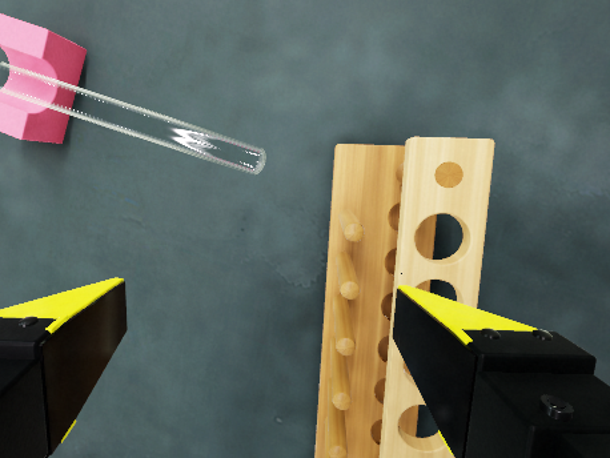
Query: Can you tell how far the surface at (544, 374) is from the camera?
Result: 75 mm
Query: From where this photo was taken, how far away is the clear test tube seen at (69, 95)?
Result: 206 mm
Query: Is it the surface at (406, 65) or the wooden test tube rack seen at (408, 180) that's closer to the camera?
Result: the wooden test tube rack seen at (408, 180)
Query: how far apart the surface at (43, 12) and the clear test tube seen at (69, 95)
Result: 95 mm
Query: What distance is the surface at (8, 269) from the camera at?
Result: 268 mm
